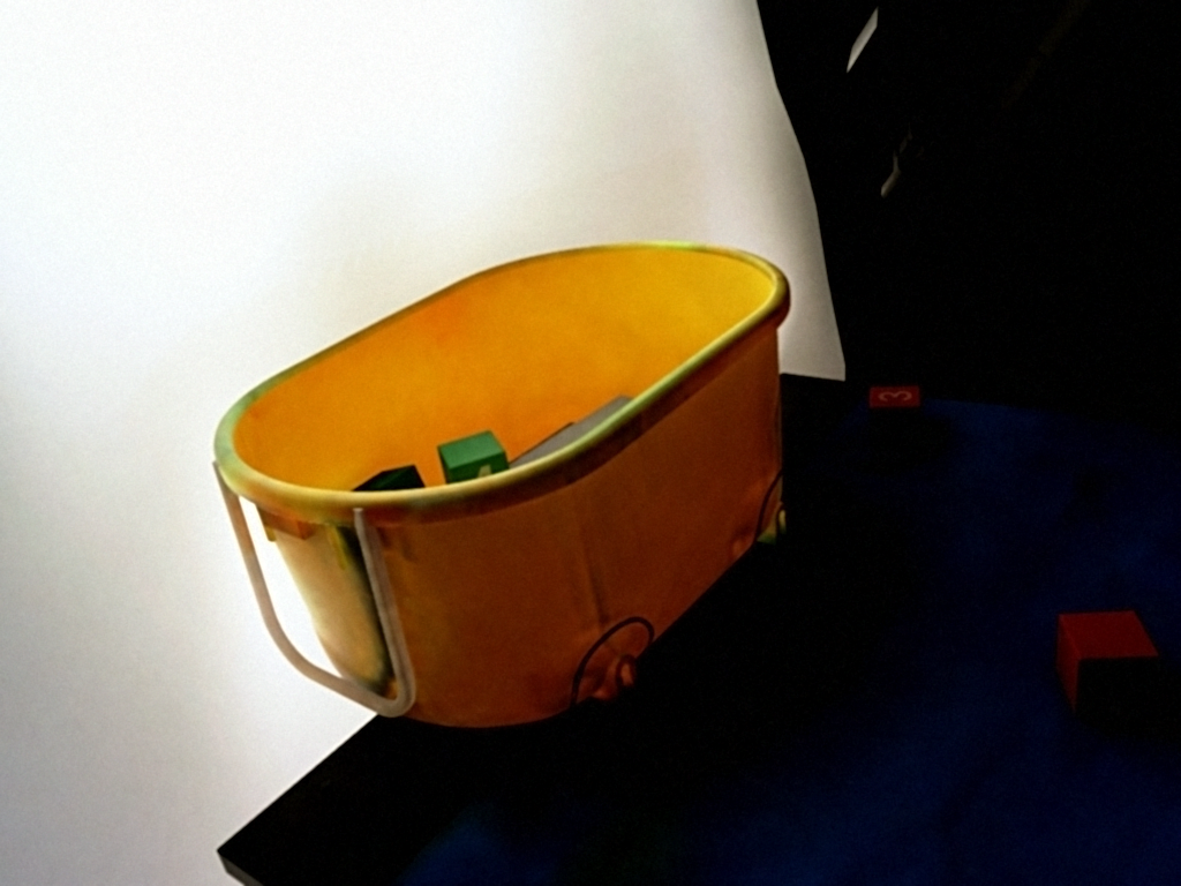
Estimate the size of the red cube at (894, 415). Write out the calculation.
Physical size ≈ 4.0 cm
Edge pixels: (894, 386), (896, 449)
Size in pixels = √((896 − 894)² + (449 − 386)²) = 63 px
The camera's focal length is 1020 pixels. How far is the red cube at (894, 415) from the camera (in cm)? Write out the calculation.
Distance = focal length × physical size / size in pixels = 1020 × 4.0 / 63 = 64.8 cm
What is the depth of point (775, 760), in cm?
41.7
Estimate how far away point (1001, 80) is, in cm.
52.0
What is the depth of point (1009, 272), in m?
0.52
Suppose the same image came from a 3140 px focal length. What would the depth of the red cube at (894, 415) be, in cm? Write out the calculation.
Distance = focal length × physical size / size in pixels = 3140 × 4.0 / 63 = 199.4 cm
